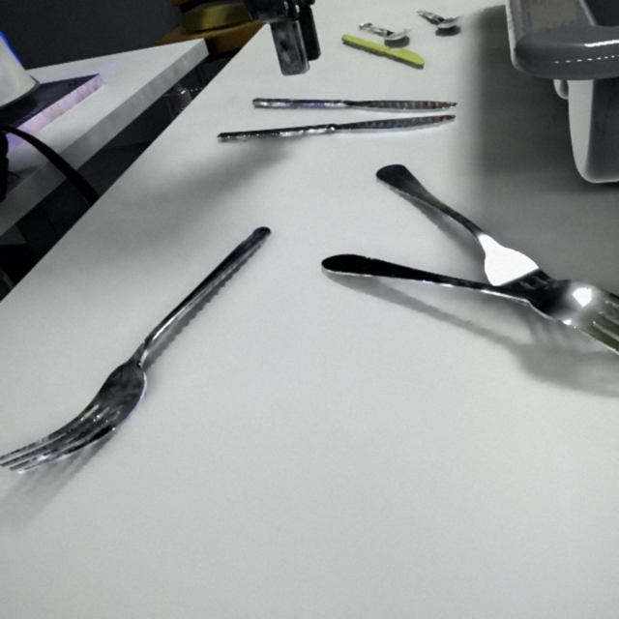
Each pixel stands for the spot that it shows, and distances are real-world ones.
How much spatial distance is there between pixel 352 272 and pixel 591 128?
0.14m

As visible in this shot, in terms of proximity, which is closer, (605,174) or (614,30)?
(614,30)

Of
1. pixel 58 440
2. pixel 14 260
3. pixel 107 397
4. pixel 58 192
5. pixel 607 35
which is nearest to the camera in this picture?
pixel 607 35

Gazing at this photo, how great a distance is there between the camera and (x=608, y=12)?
0.31 m

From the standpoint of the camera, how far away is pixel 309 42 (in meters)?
0.43

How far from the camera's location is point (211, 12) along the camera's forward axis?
178.4cm

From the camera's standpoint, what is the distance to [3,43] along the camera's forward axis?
1.952 feet

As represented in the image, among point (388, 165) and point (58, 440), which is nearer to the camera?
point (58, 440)

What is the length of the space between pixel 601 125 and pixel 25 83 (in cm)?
59.5

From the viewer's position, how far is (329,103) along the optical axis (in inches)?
19.90

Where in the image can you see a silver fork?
(128, 374)

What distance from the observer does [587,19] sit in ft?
0.77

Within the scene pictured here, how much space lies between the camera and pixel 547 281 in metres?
0.26

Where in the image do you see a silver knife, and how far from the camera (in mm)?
[305,131], 468 mm

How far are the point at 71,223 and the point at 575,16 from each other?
0.61m

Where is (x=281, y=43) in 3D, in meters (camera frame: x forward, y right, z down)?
(0.403, -0.021, -0.199)

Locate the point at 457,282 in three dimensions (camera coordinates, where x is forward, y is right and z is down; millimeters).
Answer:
(252, 69, -12)

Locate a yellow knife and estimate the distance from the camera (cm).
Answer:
[416,59], 54.9 cm

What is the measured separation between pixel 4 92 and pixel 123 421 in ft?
1.62

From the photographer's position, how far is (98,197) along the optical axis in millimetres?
514
